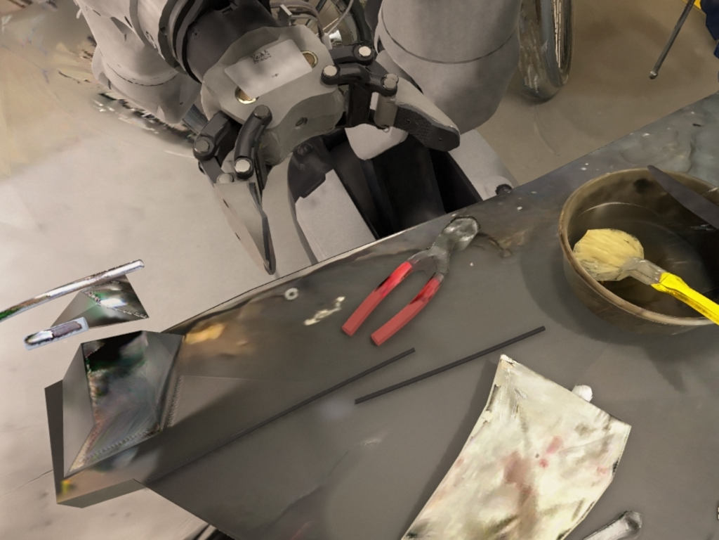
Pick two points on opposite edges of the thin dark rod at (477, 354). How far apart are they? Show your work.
Actual size ≈ 20.2 cm
Edges: (355, 402), (544, 328)
Size in the image = √((544 − 355)² + (402 − 328)²) = 203 px
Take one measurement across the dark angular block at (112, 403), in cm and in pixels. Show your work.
Actual size ≈ 10.7 cm
Edges: (63, 404), (169, 402)
Size in the image = √((169 − 63)² + (404 − 402)²) = 106 px
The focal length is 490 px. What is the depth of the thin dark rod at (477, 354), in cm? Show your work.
Distance = focal length × actual size / size in the image = 490 × 20.2 / 203 = 48.8 cm
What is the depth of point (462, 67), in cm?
77.7
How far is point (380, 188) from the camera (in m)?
1.309
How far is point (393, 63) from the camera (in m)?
0.854
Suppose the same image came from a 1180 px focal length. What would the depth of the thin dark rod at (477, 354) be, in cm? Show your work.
Distance = focal length × actual size / size in the image = 1180 × 20.2 / 203 = 117.4 cm
